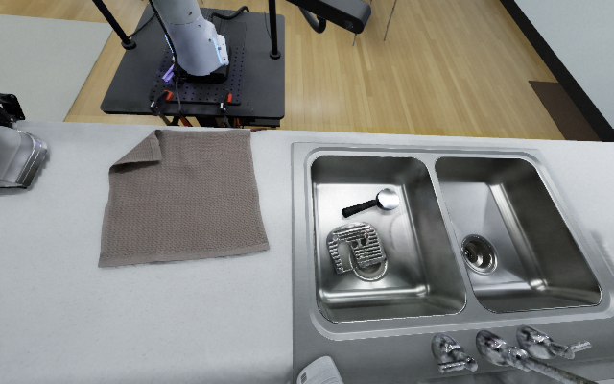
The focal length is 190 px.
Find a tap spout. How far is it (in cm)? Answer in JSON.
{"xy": [569, 377], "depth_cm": 28.0}
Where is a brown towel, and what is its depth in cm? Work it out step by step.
Position in the image: (192, 195)
Edges: (108, 199), (258, 194)
Span in pixels = sqrt((258 - 108)^2 + (199 - 194)^2) = 150 px
Physical span: about 34.5 cm
Depth = focal length * physical span / span in pixels = 190 * 34.5 / 150 = 43.7 cm
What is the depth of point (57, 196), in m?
0.428
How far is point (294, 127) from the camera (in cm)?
160.8
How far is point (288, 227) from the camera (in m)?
0.454
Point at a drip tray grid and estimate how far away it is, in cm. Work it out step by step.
Position in the image: (377, 234)
Edges: (348, 223), (360, 267)
Span in pixels = sqrt((360 - 348)^2 + (267 - 223)^2) = 46 px
Physical span: about 13.2 cm
Depth = focal length * physical span / span in pixels = 190 * 13.2 / 46 = 54.5 cm
